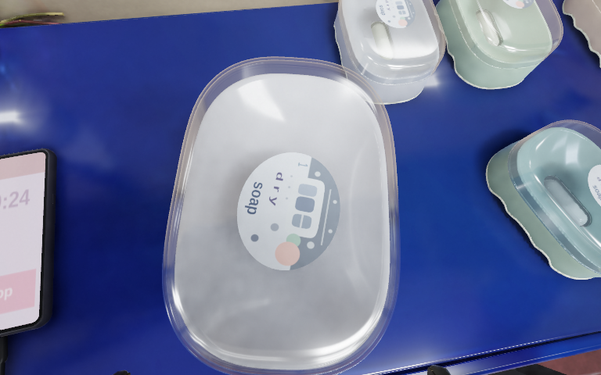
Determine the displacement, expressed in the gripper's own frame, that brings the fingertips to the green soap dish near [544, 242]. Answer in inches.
right 8.8 inches, then down 1.4 inches, then forward 5.7 inches
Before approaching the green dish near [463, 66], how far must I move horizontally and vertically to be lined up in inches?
right 7.5 inches, then up 4.7 inches
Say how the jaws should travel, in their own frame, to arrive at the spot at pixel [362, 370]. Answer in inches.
right 2.3 inches, then down 4.8 inches, then forward 4.0 inches
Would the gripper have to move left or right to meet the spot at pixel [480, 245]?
right
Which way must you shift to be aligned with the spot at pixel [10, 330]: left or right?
left
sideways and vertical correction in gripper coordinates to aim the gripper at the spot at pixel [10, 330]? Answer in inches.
left 8.3 inches, then down 3.3 inches
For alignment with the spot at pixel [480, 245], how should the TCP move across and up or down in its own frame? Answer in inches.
right 7.0 inches, then down 1.7 inches
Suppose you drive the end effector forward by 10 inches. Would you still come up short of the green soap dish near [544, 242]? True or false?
false
